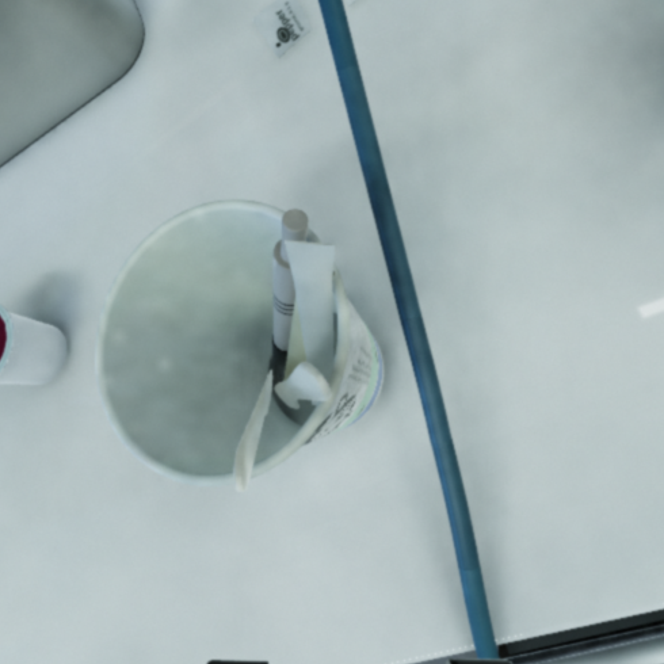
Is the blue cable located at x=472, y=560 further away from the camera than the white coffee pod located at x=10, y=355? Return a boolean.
false
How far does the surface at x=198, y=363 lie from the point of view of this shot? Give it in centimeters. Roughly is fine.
22 centimeters
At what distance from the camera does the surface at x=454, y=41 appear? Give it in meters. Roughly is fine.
0.27 meters
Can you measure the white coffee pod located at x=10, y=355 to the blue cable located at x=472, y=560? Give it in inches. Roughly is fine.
10 inches
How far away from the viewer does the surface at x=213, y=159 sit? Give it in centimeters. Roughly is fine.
31 centimeters
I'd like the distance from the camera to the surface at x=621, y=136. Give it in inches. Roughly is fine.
9 inches
